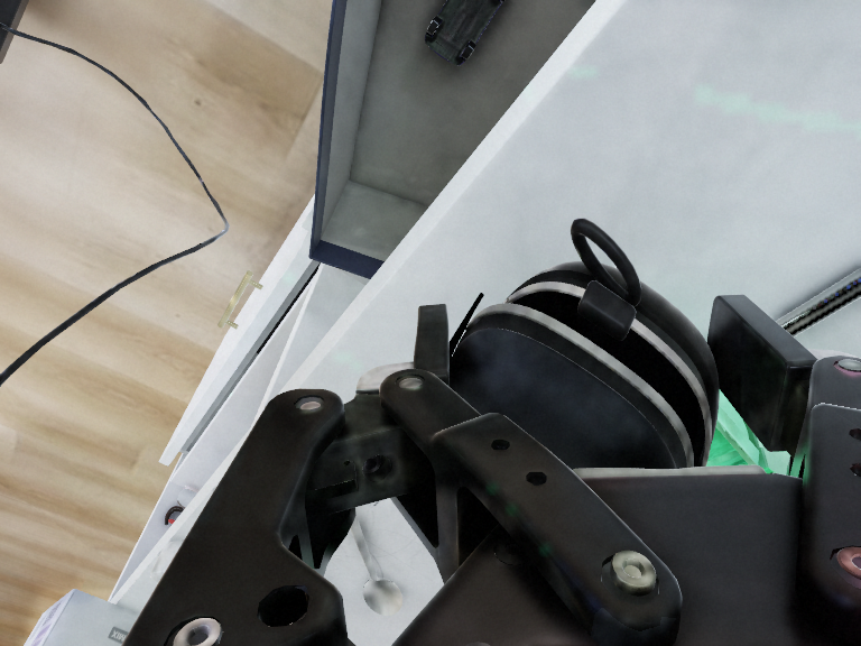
Query: Does aligning the hand with the small dark toy car @ 441,35 involve moving right? Answer yes or no.
Result: No
Query: How far to go forward till I'm level with the small dark toy car @ 441,35?
Result: 29.8 centimetres or so.
Query: Hey, is the hand aimed at point 526,158 to within about 1 centimetre? Answer yes or no.
Result: No
